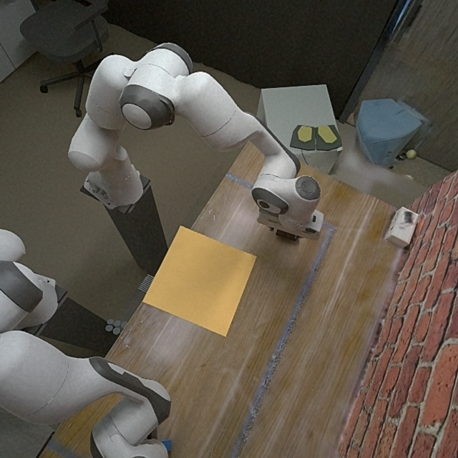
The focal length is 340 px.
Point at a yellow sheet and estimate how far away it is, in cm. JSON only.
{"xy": [185, 290], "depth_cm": 117.8}
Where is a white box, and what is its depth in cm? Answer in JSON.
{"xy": [408, 221], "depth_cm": 129.3}
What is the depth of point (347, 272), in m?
1.244
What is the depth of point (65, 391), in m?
0.568
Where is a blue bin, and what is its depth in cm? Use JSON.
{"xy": [372, 144], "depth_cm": 215.6}
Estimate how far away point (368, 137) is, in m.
2.128
